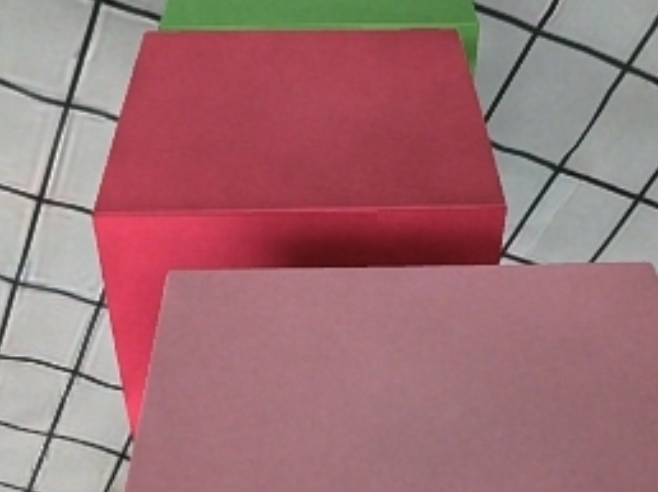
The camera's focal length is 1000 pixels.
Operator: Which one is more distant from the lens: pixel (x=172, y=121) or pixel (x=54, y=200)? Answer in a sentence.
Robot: In terms of distance to the camera, between pixel (x=172, y=121) and pixel (x=54, y=200) the larger belongs to pixel (x=54, y=200).
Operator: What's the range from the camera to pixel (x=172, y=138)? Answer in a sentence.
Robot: Relative to the camera, pixel (x=172, y=138) sits at a depth of 18.8 cm.
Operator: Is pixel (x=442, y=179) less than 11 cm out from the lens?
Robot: No
